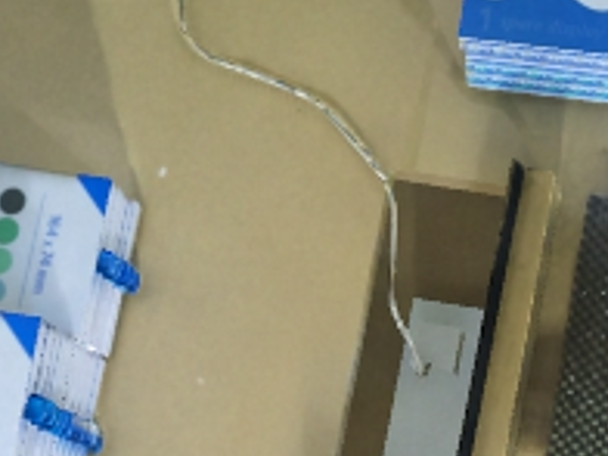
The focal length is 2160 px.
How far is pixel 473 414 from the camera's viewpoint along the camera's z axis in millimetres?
1318

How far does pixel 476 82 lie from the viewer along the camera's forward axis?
1433 mm

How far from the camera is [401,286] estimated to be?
154.2 centimetres

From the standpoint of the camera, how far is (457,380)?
1.488m

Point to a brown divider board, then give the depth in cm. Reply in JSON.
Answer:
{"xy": [516, 333], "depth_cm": 133.8}

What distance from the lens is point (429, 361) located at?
146.8cm

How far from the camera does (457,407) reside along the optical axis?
1.484m

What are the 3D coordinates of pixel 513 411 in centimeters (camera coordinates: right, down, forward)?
(12.9, 11.3, 133.2)

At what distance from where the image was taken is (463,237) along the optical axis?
1.543m

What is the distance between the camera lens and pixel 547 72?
1398mm

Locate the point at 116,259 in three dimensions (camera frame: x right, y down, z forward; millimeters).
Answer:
(-120, 20, 1401)
